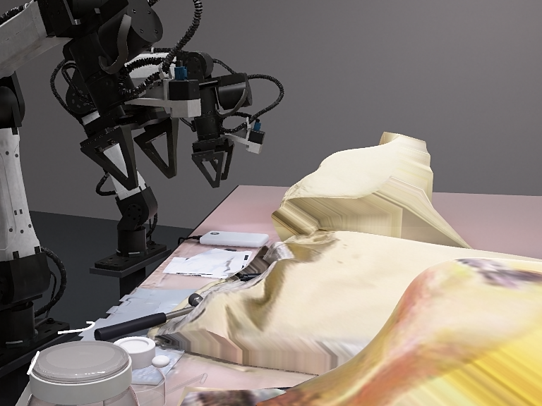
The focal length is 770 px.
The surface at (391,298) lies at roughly 1.17 m from the camera.
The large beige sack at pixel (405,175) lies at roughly 1.48 m from the camera.
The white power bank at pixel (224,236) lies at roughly 1.86 m from the camera.
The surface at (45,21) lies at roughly 1.00 m from the camera.
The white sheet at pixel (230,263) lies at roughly 1.67 m from the camera.
